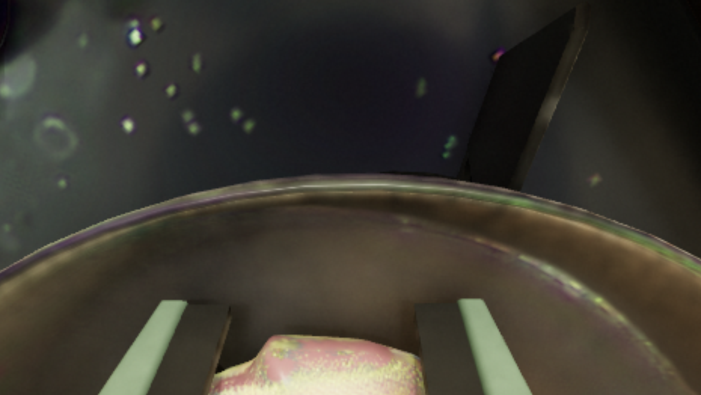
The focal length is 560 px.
1. The spot at column 228, row 55 closer than the pan support at column 531, row 100?
no
2. Which has the larger distance to the camera, the spot at column 404, row 294 or the spot at column 154, row 350?
the spot at column 404, row 294
3. Which is at a greater distance from the camera, the spot at column 367, row 243 or the spot at column 658, row 125?
the spot at column 658, row 125
4. Please tell me the depth of the spot at column 587, row 240 as seen from the camera. No need to be exact.
about 4 in
5. Looking at this photo, what's the depth of the spot at column 456, row 374? No need to be exact.
about 3 in
6. Estimate the distance that separates the spot at column 154, row 350 and the pan support at column 531, row 100. No need to be exact.
about 3 in
